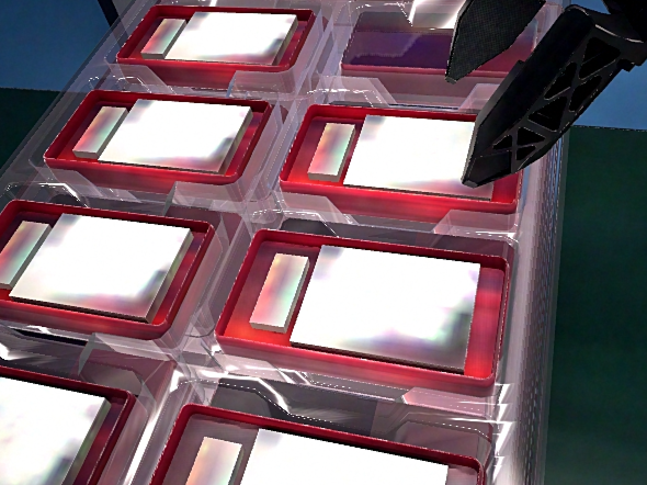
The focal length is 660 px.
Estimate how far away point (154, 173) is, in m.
0.33
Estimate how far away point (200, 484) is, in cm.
23.2
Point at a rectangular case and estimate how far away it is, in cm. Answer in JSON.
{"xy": [393, 328], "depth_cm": 25.9}
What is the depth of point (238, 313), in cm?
28.1
